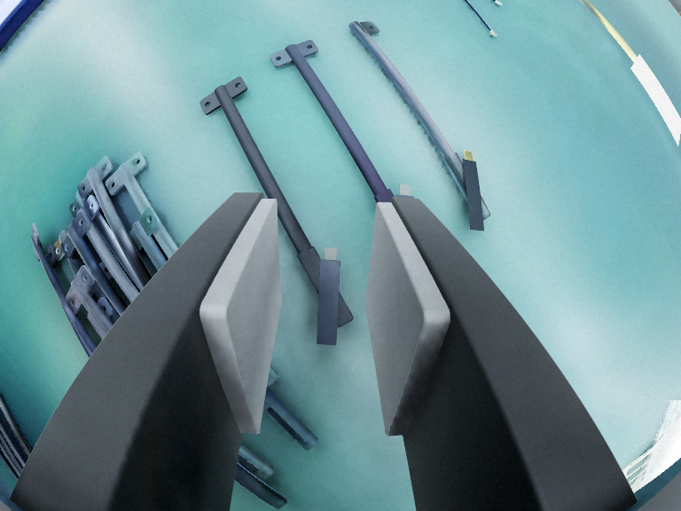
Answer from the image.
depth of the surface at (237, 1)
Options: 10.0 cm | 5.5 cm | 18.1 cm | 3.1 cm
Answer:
10.0 cm
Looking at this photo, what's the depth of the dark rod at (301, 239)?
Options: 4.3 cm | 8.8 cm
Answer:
8.8 cm
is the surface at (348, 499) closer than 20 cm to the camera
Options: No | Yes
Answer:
Yes
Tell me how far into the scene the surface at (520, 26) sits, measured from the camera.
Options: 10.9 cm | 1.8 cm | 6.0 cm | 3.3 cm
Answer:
10.9 cm
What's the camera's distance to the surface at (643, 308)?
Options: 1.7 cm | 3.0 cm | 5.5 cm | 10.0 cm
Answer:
10.0 cm
